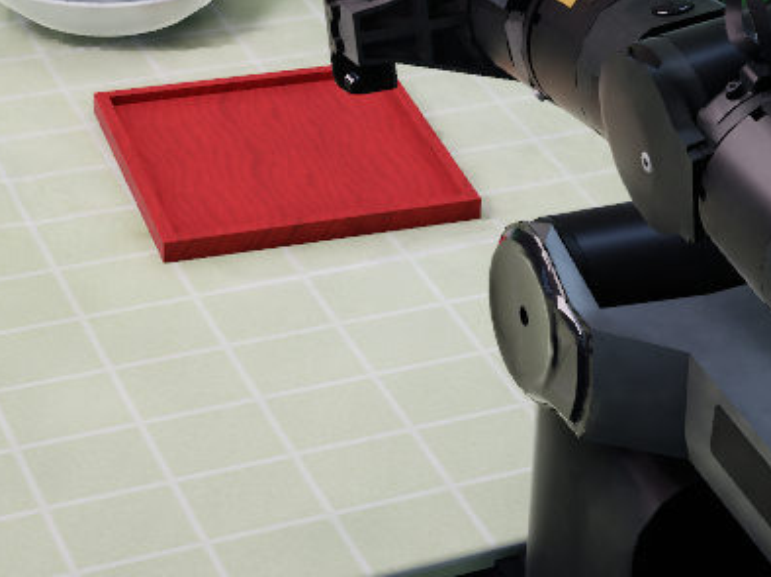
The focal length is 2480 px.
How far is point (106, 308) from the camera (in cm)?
100.2
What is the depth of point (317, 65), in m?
1.20
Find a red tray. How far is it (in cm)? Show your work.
Pixel: (282, 180)
Edge pixels: (125, 178), (436, 134)
Size in the image = sqrt((436 - 125)^2 + (178 - 134)^2) = 314 px
Real size: about 14.2 cm
Distance = focal length * real size / size in the image = 2480 * 14.2 / 314 = 112.2 cm
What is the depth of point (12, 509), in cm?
88.3
